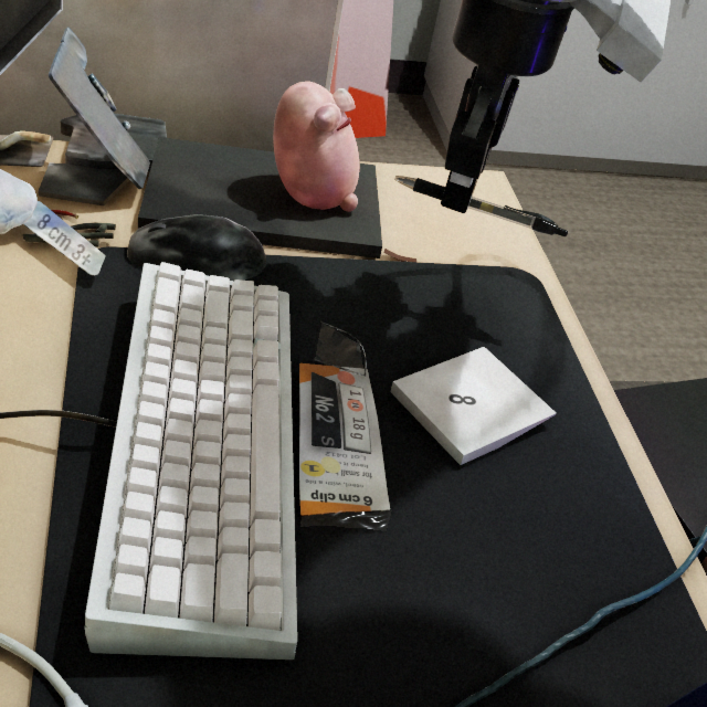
Q: Let me check the distance from the white box at (453, 397) to the pen at (484, 207).
A: 6.2 inches.
Q: Please identify which of the white box at (453, 397) and the spot at pixel (365, 49) is nearest the camera.
A: The white box at (453, 397).
Q: I'm trying to tell which is farther from the camera, the blue cable at (515, 672) or the spot at pixel (397, 331).
A: The spot at pixel (397, 331).
Q: please estimate depth for the white keyboard at (196, 367)
A: 26.4 inches.
Q: Estimate the extra distance from the camera to the spot at pixel (169, 204) compared with the spot at pixel (341, 456).
A: 7.6 inches.
